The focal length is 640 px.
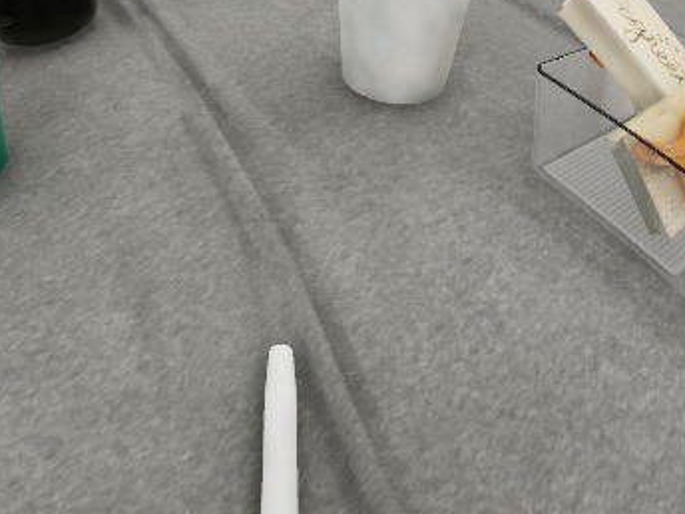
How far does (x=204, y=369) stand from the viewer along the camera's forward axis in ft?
0.730

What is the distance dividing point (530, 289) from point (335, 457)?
0.365 feet

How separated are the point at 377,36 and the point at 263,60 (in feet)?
0.283

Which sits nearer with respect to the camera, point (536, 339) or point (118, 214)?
point (536, 339)

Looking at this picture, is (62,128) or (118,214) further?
(62,128)

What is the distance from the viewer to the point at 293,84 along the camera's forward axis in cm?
35.3

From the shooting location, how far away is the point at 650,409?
22.2 centimetres

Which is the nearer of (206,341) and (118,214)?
(206,341)

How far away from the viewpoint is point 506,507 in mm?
195

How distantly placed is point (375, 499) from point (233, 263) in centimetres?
11.4

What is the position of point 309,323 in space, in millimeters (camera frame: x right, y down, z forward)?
(-12, 24, 234)

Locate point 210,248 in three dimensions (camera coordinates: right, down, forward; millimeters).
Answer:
(-55, -4, 264)

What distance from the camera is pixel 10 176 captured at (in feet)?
0.946

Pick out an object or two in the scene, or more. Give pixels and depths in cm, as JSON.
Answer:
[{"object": "rubber stamp", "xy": [648, 80], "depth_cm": 27.1}, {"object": "white cup", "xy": [407, 56], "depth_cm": 32.0}]

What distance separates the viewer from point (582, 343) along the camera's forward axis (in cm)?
24.2

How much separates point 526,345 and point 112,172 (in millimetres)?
204

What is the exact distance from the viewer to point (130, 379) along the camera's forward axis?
0.217 meters

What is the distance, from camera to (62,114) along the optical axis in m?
0.326
